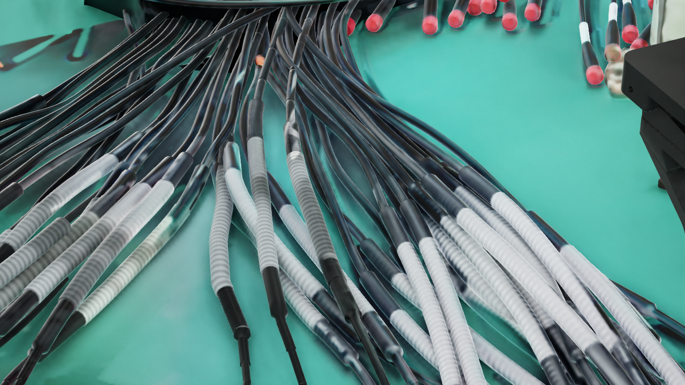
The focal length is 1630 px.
- State how much farther from the camera the spot at (354, 67) is than the spot at (320, 228). (in centimetres)
- 13.6 cm, approximately.
- State how much farther from the camera the black cables @ (591, 74) is than the spot at (252, 199). (in centimetres)
- 11.4 cm, approximately.
- Estimate the camera's range to the spot at (141, 215). (in centimetres)
- I'd estimate 71.6 cm.
